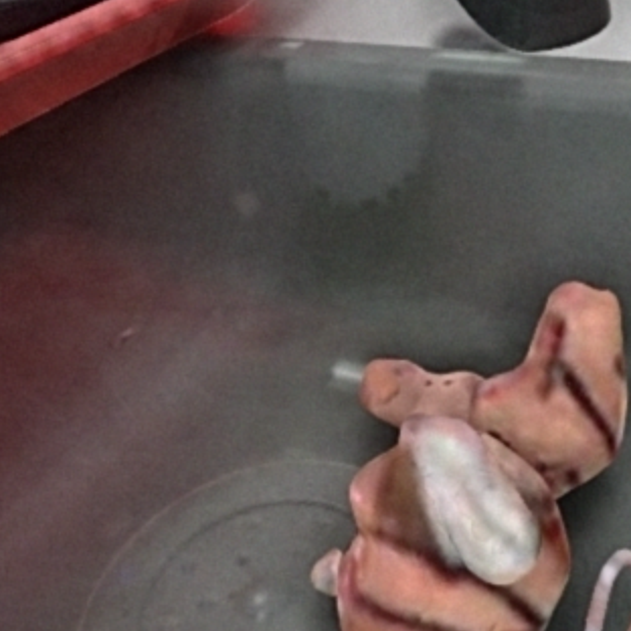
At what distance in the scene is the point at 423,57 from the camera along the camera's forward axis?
174 mm

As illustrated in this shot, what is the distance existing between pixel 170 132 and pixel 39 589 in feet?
0.338

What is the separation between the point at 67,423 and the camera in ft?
0.680

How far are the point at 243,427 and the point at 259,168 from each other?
58mm

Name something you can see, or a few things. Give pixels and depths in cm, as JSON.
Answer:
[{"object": "orange tiger plush toy", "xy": [498, 458], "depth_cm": 12.4}]

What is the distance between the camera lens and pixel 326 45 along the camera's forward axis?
0.621ft

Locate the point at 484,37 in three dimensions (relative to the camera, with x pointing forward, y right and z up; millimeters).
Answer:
(188, 37, 61)

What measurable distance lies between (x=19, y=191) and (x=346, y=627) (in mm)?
170

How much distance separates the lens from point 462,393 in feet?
0.514

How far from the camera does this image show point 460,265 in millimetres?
184

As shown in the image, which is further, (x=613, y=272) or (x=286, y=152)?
(x=286, y=152)

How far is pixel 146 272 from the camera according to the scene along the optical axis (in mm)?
241

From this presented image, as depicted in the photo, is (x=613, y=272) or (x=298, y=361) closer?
(x=613, y=272)

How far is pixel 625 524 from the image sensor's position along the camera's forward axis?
0.152 metres

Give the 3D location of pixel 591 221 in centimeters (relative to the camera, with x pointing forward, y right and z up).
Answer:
(16.0, 5.2, 1.8)

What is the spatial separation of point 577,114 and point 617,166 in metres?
0.012

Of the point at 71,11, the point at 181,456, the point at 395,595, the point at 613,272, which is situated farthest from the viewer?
the point at 71,11

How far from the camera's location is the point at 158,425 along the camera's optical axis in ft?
0.658
